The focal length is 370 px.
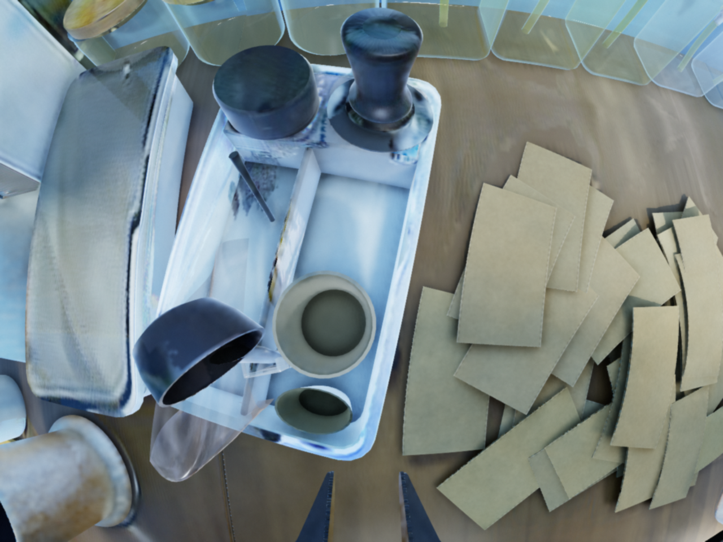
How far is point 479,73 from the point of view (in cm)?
28.6

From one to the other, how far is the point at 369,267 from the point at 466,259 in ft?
0.232

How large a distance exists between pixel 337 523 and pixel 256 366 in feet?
0.463

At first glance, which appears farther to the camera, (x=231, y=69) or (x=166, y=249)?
(x=166, y=249)

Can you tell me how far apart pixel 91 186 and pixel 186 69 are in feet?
0.532

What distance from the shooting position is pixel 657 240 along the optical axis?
0.254 meters

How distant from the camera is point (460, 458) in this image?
239 millimetres

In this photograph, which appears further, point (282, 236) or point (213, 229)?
point (213, 229)

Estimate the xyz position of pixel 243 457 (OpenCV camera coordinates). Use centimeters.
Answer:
(-8.8, 13.8, 24.2)

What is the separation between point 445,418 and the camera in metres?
0.242

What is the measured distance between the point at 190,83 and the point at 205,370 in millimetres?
284

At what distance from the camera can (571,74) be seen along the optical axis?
0.286m

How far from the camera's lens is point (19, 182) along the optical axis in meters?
0.206

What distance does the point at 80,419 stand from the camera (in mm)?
240

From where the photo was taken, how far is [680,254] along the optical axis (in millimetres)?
240

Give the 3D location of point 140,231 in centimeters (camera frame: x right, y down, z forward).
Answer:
(-13.9, -2.5, 20.3)
